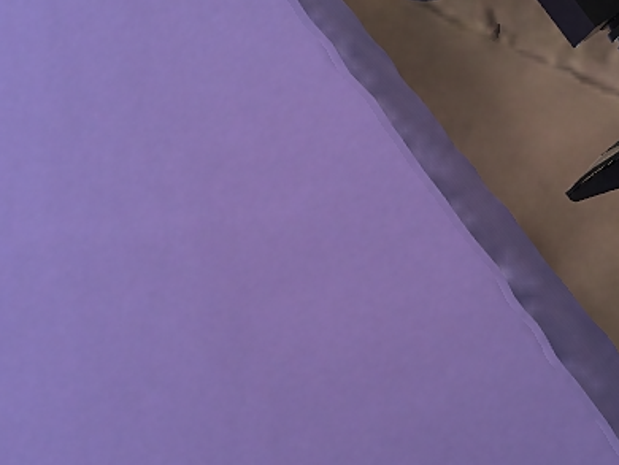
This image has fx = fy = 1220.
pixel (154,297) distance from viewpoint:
8.5 inches
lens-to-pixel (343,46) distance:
8.8 inches
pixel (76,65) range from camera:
8.5 inches
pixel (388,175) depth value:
8.3 inches
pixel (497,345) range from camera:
8.3 inches
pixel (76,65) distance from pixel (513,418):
3.9 inches
